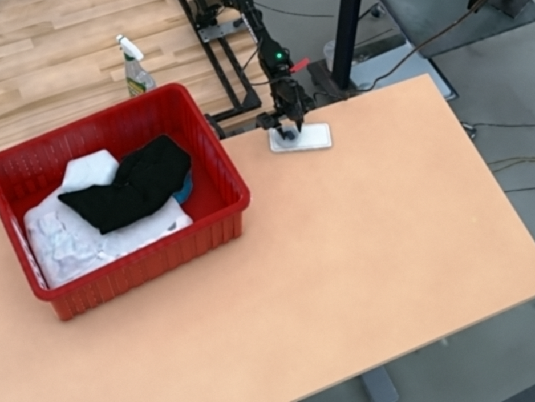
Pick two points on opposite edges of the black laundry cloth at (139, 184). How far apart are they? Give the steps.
True span ~ 32.8 cm
Edge pixels: (82, 218), (190, 155)
Apparent span = sqrt((190 - 82)**2 + (218 - 155)**2) = 125 px
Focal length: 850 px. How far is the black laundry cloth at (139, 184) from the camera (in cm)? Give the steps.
Distance from the camera = focal length * true span / apparent span = 850 * 32.8 / 125 = 223.0 cm
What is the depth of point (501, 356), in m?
3.08
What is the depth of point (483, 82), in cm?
378.6
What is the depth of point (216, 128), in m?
2.54
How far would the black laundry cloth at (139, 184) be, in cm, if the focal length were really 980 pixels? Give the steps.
Distance from the camera = focal length * true span / apparent span = 980 * 32.8 / 125 = 257.2 cm
